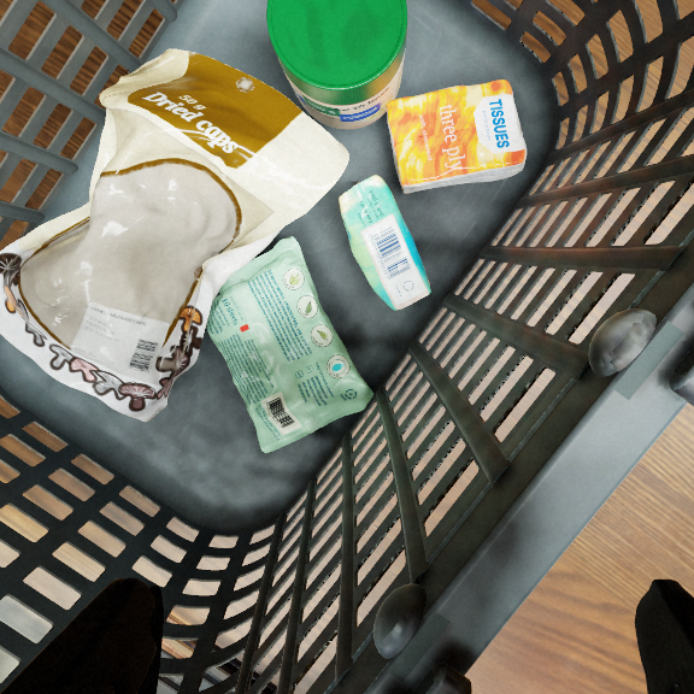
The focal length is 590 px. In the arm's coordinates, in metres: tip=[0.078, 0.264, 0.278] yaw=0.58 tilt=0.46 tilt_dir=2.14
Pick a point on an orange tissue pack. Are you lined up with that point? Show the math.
Orange tissue pack: pixel (436, 139)
Going straight down, the gripper lands at: (383, 365)
Offset right in the image ≈ 0.030 m
Offset up in the image ≈ 0.136 m
Image right, in the arm's axes = (cos(yaw), sin(yaw)) = (cos(0.58), sin(0.58)) = (0.836, 0.548)
Image up, in the arm's axes = (-sin(yaw), cos(yaw)) = (-0.548, 0.836)
Move = offset right × image right + offset up × image up = 0.030 × (0.836, 0.548) + 0.136 × (-0.548, 0.836) = (-0.049, 0.130) m
Target = tip + move = (0.078, 0.264) + (-0.049, 0.130) = (0.029, 0.394) m
Distance to move = √((-0.049)² + 0.130²) = 0.139 m
Lined up (within 0.02 m)? 0.139 ≥ 0.02, so no
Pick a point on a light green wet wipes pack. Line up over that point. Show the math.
Light green wet wipes pack: pixel (288, 368)
Going straight down, the gripper lands at: (383, 365)
Offset right in the image ≈ -0.059 m
Offset up in the image ≈ 0.001 m
Image right, in the arm's axes = (cos(yaw), sin(yaw)) = (cos(0.58), sin(0.58)) = (0.836, 0.548)
Image up, in the arm's axes = (-sin(yaw), cos(yaw)) = (-0.548, 0.836)
Move = offset right × image right + offset up × image up = -0.059 × (0.836, 0.548) + 0.001 × (-0.548, 0.836) = (-0.050, -0.031) m
Target = tip + move = (0.078, 0.264) + (-0.050, -0.031) = (0.028, 0.233) m
Distance to move = √((-0.050)² + (-0.031)²) = 0.059 m
Lined up to begin with (within 0.02 m)? 0.059 ≥ 0.02, so no
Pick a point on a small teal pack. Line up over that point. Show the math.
Small teal pack: pixel (363, 206)
Going straight down, the gripper lands at: (383, 365)
Offset right in the image ≈ -0.011 m
Offset up in the image ≈ 0.096 m
Image right, in the arm's axes = (cos(yaw), sin(yaw)) = (cos(0.58), sin(0.58)) = (0.836, 0.548)
Image up, in the arm's axes = (-sin(yaw), cos(yaw)) = (-0.548, 0.836)
Move = offset right × image right + offset up × image up = -0.011 × (0.836, 0.548) + 0.096 × (-0.548, 0.836) = (-0.062, 0.074) m
Target = tip + move = (0.078, 0.264) + (-0.062, 0.074) = (0.016, 0.338) m
Distance to move = √((-0.062)² + 0.074²) = 0.097 m
Lined up to begin with (within 0.02 m)? 0.097 ≥ 0.02, so no
